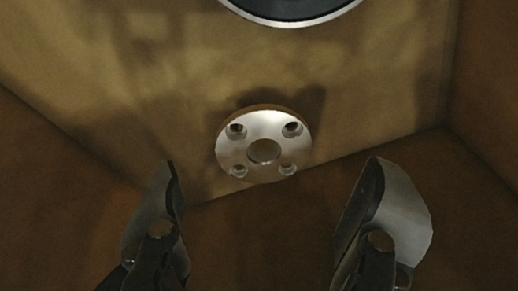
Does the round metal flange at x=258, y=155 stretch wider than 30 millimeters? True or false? true
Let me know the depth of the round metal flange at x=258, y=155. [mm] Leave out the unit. 155
